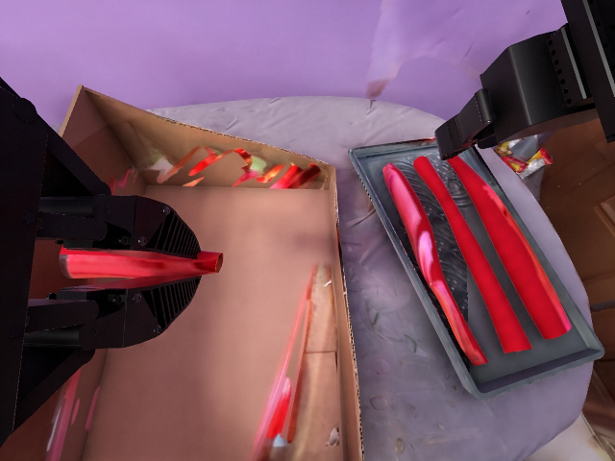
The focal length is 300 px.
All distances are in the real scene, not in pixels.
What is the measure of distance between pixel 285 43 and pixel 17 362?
1.521ft

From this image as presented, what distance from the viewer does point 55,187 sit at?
0.325 ft

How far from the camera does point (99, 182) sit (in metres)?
0.103

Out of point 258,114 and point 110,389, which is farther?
point 258,114

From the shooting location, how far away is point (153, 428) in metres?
0.265

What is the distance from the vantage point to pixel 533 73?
186 mm

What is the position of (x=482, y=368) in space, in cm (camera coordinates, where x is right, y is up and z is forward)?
(18.3, -14.4, 31.2)

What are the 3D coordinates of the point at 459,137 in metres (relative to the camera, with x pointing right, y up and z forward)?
(0.136, 0.083, 0.265)

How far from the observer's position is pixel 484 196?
384mm

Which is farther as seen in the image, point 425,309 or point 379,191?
point 379,191

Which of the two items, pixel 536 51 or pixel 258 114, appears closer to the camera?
pixel 536 51

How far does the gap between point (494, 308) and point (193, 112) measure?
1.529 ft

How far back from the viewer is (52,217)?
8.4 cm

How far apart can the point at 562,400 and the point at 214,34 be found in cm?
58.9

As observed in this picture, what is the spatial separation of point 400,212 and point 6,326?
14.23 inches

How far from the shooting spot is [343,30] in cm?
42.5

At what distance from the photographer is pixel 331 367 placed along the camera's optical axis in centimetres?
30.2
